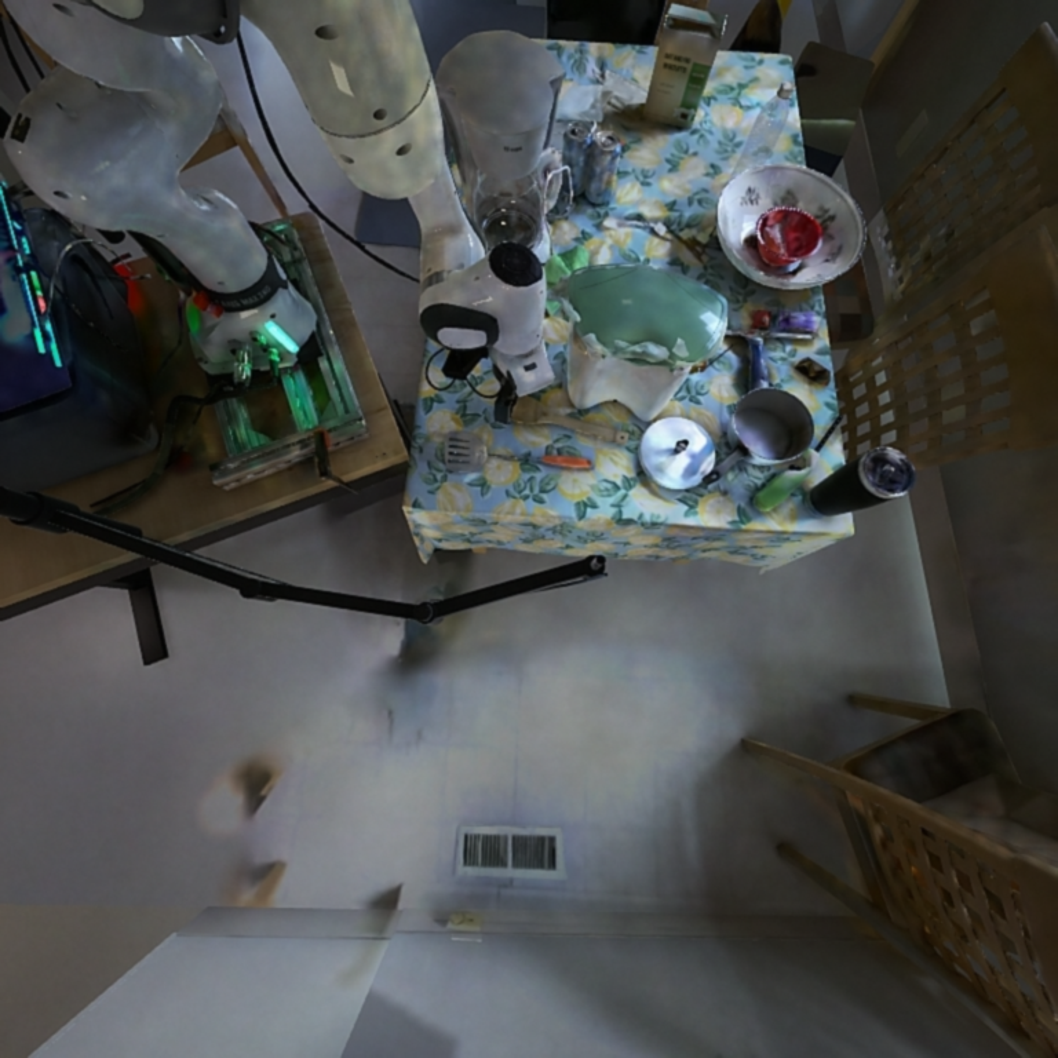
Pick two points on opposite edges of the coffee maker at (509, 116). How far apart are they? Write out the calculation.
True size ≈ 20.3 cm
Opposite edges: (448, 133), (557, 103)
Size in the image = √((557 − 448)² + (133 − 103)²) = 113 px
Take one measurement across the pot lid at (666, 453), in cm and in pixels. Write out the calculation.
True size ≈ 15.5 cm
Opposite edges: (638, 453), (714, 453)
Size in the image = 714 − 638 = 76 px
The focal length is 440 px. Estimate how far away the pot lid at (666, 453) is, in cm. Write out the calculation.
Depth = focal length × true size ÷ size in the image = 440 × 15.5 ÷ 76 = 89.7 cm
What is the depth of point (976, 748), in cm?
106.0
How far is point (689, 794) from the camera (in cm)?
142.9
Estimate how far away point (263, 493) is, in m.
0.792
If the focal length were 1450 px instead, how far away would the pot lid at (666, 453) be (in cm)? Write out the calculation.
Depth = focal length × true size ÷ size in the image = 1450 × 15.5 ÷ 76 = 295.7 cm
